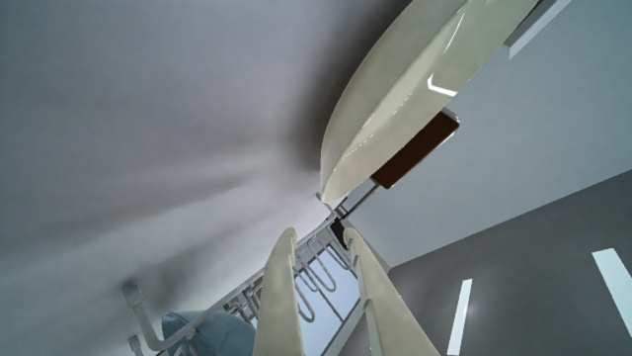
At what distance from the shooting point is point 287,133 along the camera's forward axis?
0.106 m

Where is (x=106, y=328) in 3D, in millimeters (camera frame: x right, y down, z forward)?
(-150, 108, 134)

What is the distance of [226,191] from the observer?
0.107 meters

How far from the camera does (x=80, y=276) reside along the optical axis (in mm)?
80

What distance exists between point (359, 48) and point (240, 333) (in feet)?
0.593

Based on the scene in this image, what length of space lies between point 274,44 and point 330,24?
2.5 centimetres

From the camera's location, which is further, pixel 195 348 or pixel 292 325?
pixel 195 348

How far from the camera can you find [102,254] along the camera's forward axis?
7.9 cm

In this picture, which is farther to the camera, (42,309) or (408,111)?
(408,111)

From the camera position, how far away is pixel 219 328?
0.387ft

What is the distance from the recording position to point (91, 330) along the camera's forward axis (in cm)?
12.1

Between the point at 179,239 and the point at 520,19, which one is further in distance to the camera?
the point at 520,19

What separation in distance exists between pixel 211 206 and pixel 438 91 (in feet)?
0.785

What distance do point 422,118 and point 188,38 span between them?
9.42 inches

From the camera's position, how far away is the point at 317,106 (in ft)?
0.345

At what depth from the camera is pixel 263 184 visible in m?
0.132

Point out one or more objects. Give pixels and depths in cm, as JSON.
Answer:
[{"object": "cream plate", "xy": [400, 109], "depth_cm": 21.3}, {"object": "wire plate rack", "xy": [149, 335], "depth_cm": 10.0}]

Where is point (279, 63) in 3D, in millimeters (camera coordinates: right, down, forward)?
(-13, -42, 68)
